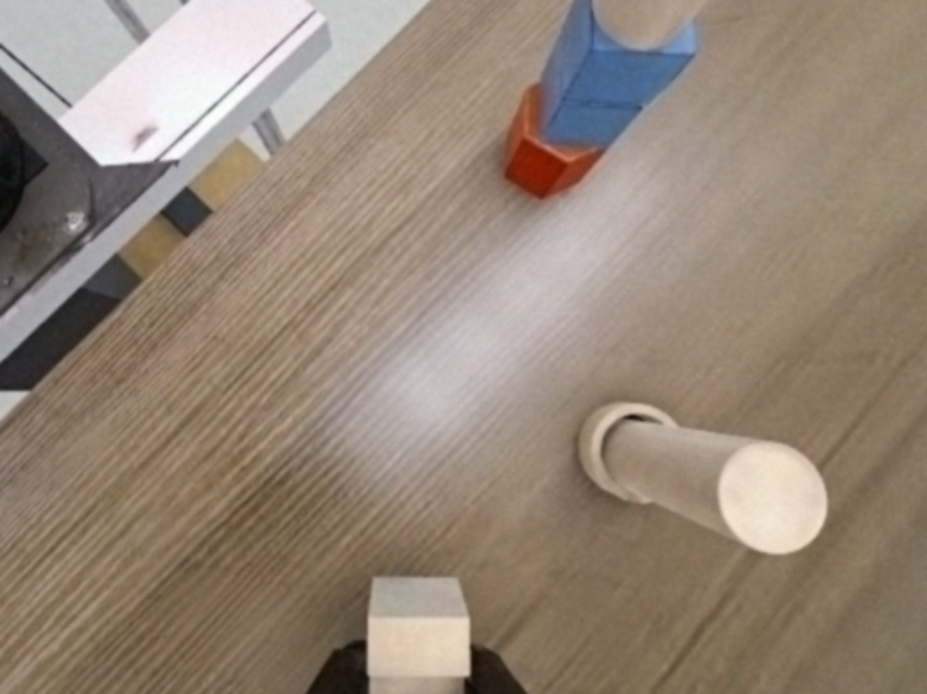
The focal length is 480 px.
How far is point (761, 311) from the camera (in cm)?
22.6
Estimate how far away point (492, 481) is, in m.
0.217
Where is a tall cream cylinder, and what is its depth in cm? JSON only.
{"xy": [753, 497], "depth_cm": 13.0}
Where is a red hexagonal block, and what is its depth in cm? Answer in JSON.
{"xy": [531, 167], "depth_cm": 21.2}
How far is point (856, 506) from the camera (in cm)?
21.5
